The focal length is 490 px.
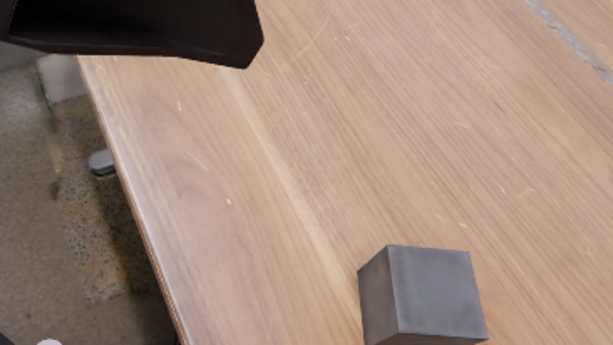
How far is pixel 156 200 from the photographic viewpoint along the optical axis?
0.341m

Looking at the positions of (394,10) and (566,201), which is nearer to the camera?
(566,201)

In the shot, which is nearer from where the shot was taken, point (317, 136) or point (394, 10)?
point (317, 136)

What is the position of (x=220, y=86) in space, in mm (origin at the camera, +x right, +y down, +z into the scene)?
(-74, -73, 406)

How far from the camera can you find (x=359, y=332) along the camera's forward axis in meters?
0.337

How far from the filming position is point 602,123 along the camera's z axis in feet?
1.642

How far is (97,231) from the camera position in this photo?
1173 millimetres

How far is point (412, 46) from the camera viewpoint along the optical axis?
0.491 meters

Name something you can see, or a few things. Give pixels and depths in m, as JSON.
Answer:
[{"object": "dark gray block", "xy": [399, 287], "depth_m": 0.302}]

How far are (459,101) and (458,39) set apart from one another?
0.261 ft

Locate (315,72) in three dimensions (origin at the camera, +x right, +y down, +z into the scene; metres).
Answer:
(0.005, -0.088, 0.442)

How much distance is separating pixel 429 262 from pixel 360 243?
0.064 metres

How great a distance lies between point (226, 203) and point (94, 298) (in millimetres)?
904

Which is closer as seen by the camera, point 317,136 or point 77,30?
point 77,30

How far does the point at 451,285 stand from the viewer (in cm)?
31.2

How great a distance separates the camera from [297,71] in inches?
17.21

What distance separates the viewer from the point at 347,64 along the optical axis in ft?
1.499

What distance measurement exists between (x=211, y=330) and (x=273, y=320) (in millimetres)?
41
